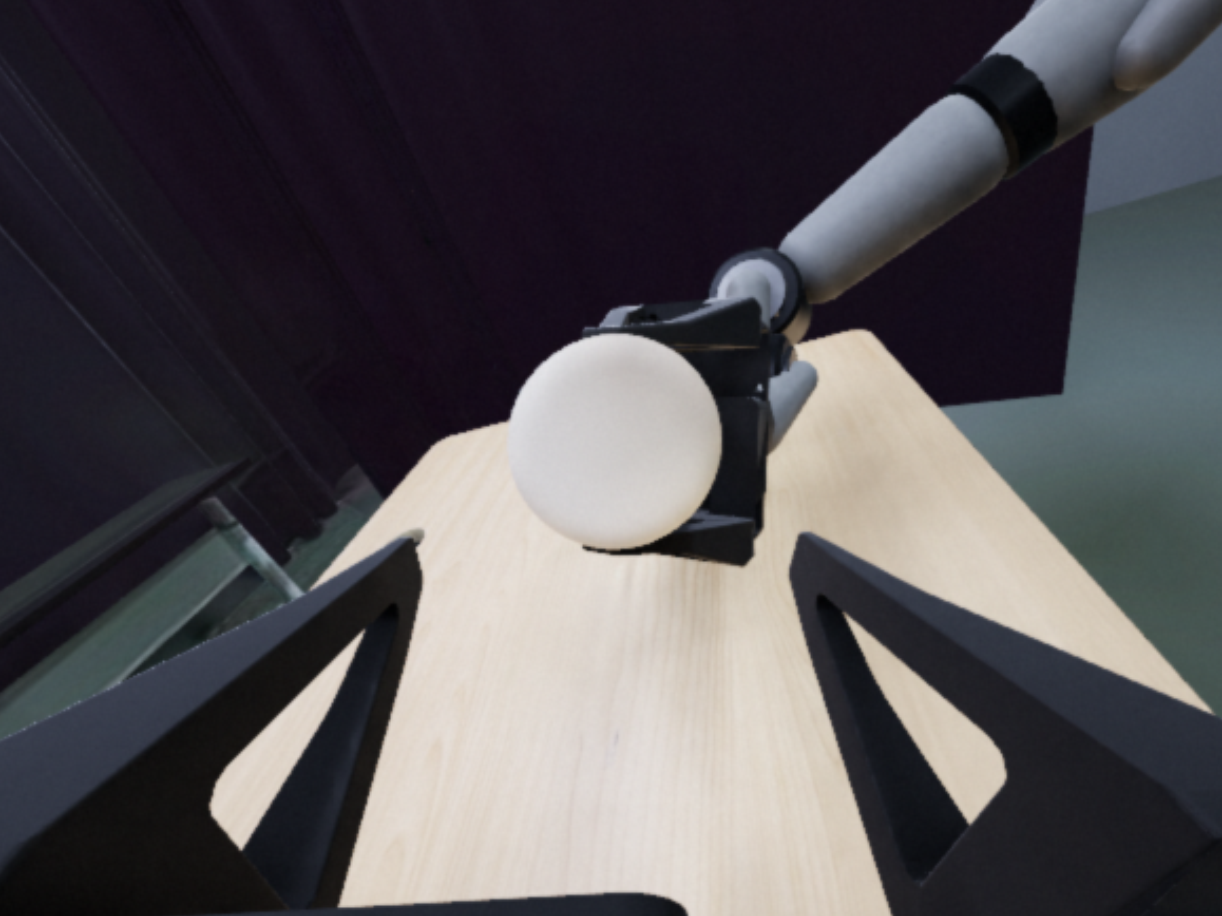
### Please work out how wide the white rounded disc is.
For the white rounded disc, the width is 0.063 m.

### Compute the depth of the white rounded disc in camera coordinates.
The distance between the lens and the white rounded disc is 0.142 m.

